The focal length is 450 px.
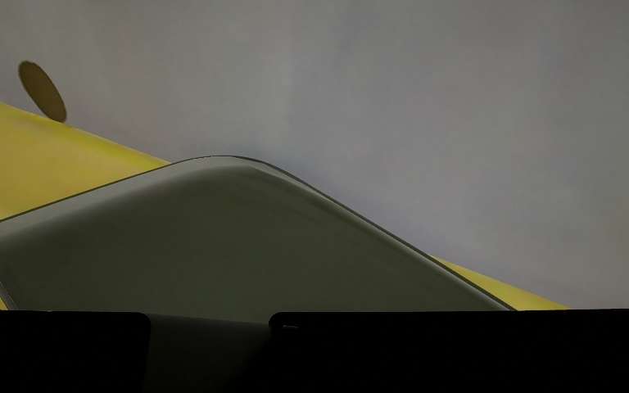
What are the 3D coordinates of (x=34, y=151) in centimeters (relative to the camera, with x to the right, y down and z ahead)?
(-11.7, -1.9, 18.9)

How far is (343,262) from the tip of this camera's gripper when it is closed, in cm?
3.5

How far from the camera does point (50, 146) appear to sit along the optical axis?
192mm

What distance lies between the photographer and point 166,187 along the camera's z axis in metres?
0.14

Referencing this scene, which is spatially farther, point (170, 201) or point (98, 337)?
point (170, 201)

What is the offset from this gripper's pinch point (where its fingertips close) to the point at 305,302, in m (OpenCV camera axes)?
(0.002, -0.007, 0.018)

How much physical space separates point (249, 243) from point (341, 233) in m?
0.03

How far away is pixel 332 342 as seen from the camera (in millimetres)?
64

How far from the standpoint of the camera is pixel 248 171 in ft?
0.49

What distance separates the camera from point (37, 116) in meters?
0.21

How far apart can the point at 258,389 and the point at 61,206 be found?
0.11 m

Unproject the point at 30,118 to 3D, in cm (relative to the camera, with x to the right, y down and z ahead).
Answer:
(-13.1, -3.6, 20.8)

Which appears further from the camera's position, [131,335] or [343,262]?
[343,262]

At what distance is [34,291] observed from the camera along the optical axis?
10.1 cm

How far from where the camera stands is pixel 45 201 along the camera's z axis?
16.6 centimetres

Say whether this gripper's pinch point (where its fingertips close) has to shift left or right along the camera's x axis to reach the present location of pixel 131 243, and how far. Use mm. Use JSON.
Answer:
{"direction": "left", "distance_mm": 43}

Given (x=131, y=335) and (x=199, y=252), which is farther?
(x=199, y=252)

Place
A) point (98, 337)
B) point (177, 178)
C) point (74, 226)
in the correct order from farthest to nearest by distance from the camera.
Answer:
point (177, 178), point (74, 226), point (98, 337)

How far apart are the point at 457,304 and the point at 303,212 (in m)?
0.05

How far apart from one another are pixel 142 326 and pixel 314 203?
0.318 ft

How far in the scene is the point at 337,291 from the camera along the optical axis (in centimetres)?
10.8

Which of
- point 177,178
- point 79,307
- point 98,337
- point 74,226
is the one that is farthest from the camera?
point 177,178

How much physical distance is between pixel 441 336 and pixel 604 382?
0.01 meters

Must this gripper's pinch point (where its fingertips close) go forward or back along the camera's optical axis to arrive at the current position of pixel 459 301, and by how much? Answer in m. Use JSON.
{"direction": "forward", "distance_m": 0.022}

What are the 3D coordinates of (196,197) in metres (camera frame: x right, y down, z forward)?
(-0.035, 0.000, 0.134)

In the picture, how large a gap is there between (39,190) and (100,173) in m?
0.02

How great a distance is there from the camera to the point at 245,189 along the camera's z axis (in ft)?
0.46
